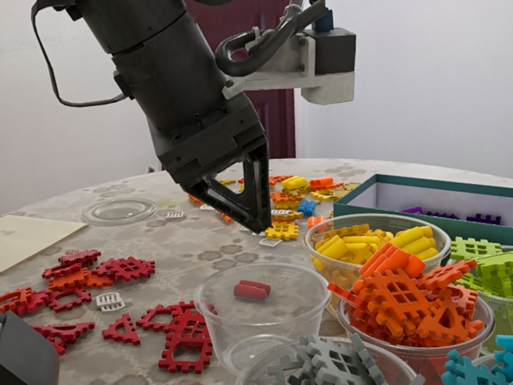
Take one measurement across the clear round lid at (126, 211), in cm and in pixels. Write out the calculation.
Actual span ≈ 14.2 cm
Edge pixels: (80, 217), (157, 207)
Apparent span = √((157 - 80)² + (217 - 207)²) = 78 px
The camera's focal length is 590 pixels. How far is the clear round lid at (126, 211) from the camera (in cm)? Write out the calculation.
Distance = focal length × actual span / apparent span = 590 × 14.2 / 78 = 107.4 cm
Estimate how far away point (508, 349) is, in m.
0.458
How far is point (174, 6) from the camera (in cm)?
33.9
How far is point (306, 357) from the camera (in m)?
0.450
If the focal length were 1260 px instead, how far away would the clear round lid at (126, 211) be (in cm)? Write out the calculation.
Distance = focal length × actual span / apparent span = 1260 × 14.2 / 78 = 229.4 cm
